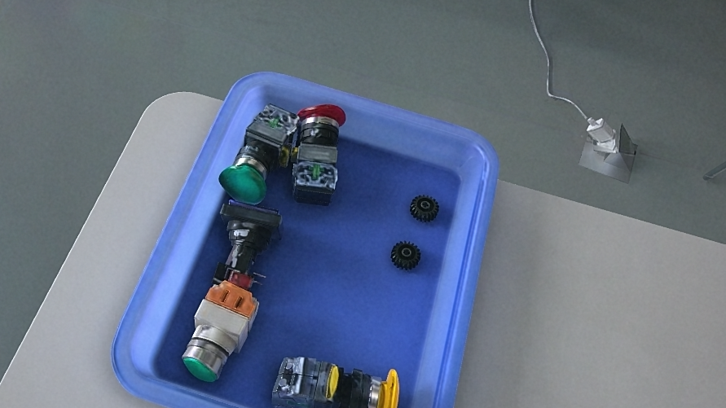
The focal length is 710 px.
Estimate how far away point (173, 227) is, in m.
0.497
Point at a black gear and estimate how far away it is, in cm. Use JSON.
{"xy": [410, 257], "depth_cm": 53.0}
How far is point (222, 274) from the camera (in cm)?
50.5
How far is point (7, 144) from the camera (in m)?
1.440
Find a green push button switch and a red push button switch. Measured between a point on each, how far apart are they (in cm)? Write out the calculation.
Green push button switch: pixel (242, 177), depth ≈ 52.0 cm
Red push button switch: pixel (309, 178), depth ≈ 53.5 cm
Difference across the image ≈ 4.9 cm
Depth difference = 53.5 − 52.0 = 1.5 cm
Total distance = √(difference across the image² + depth difference²) = √(4.9² + 1.5²) = 5.1 cm
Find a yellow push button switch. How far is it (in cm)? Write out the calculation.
Location: (298, 378)
Opposite edges: (277, 379), (398, 401)
Apparent size = √((398 − 277)² + (401 − 379)²) = 123 px
Physical size ≈ 7.7 cm
Depth = focal length × physical size ÷ apparent size = 710 × 7.7 ÷ 123 = 44.4 cm
